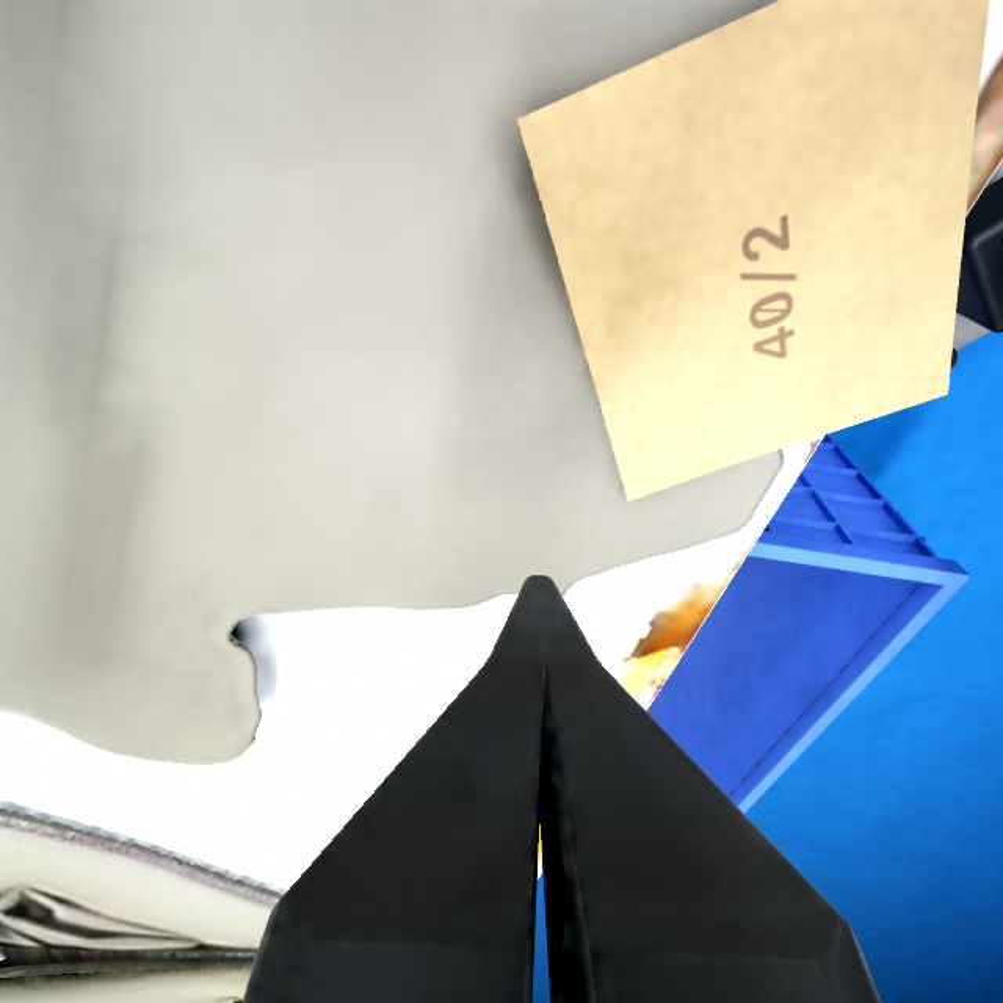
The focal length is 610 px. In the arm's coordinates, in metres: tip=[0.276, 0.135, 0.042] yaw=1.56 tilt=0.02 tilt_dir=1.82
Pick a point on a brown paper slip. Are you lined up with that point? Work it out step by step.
Brown paper slip: pixel (790, 159)
Where the gripper would land: (531, 440)
Offset right in the picture ~ 0.056 m
Offset up in the picture ~ 0.068 m
Picture right, in the arm's axes = (cos(yaw), sin(yaw)) = (cos(1.56), sin(1.56)) = (0.011, 1.000)
Picture up, in the arm's axes = (-sin(yaw), cos(yaw)) = (-1.000, 0.011)
Move = offset right * picture right + offset up * picture up = 0.056 * (0.011, 1.000) + 0.068 * (-1.000, 0.011) = (-0.067, 0.057) m
Goal = tip + move = (0.276, 0.135) + (-0.067, 0.057) = (0.209, 0.192) m
Length of the move = sqrt((-0.067)**2 + 0.057**2) = 0.088 m
Lined up (within 0.02 m)? 0.088 >= 0.02, so no
